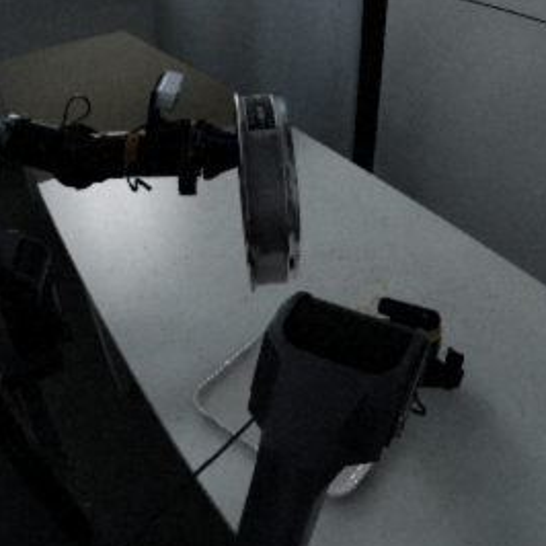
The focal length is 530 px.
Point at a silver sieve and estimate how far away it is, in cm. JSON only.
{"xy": [261, 150], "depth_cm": 46.3}
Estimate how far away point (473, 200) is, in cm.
153.3
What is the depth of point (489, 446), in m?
0.634
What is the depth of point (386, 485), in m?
0.595
